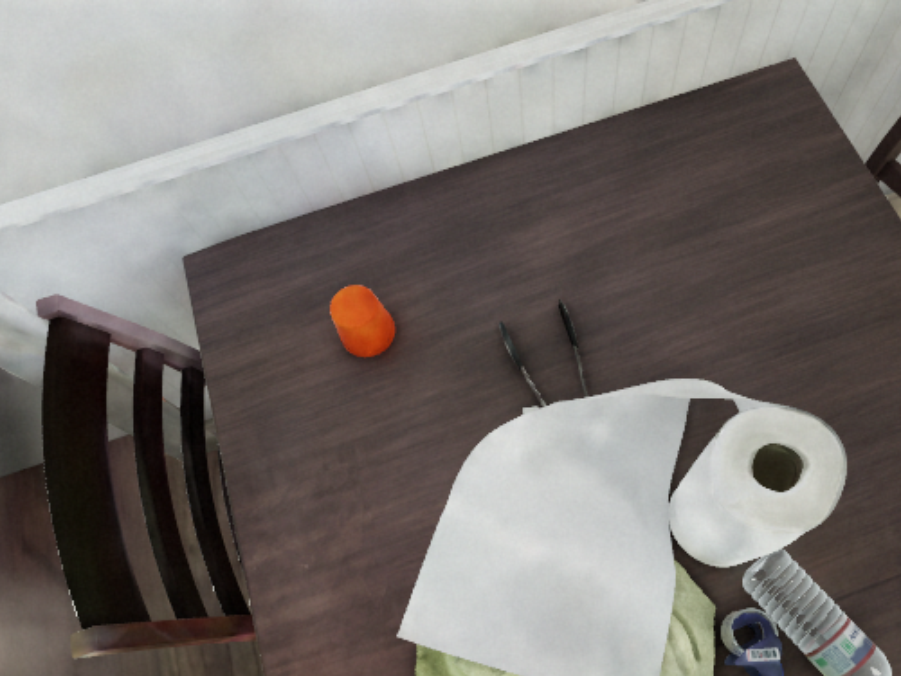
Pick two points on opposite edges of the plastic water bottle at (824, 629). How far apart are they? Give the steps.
Actual span ≈ 6.1 cm
Edge pixels: (802, 651), (843, 613)
Span in pixels = √((843 - 802)² + (651 - 613)²) = 56 px
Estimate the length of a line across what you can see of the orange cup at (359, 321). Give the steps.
Actual span ≈ 7.3 cm
Edge pixels: (338, 336), (383, 306)
Span in pixels = √((383 - 338)² + (336 - 306)²) = 54 px
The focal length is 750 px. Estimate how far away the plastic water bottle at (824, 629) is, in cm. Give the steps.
Depth = focal length × actual span / span in pixels = 750 × 6.1 / 56 = 81.7 cm
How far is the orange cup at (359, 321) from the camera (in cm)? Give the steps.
Depth = focal length × actual span / span in pixels = 750 × 7.3 / 54 = 101.4 cm
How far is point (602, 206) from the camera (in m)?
1.090
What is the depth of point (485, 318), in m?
1.040
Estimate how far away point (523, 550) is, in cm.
81.1
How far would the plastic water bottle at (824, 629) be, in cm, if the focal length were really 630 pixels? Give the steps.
Depth = focal length × actual span / span in pixels = 630 × 6.1 / 56 = 68.6 cm
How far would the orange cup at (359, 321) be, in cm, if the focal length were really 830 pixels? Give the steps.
Depth = focal length × actual span / span in pixels = 830 × 7.3 / 54 = 112.2 cm
